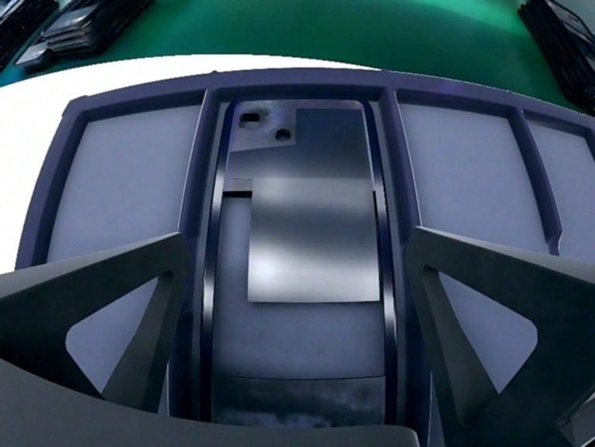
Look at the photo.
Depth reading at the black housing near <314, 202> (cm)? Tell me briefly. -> The depth is 11.3 centimeters.
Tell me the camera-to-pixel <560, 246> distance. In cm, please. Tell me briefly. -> It's 11.0 centimeters away.
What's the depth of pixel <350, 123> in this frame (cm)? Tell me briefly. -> Close to 12.6 centimeters.
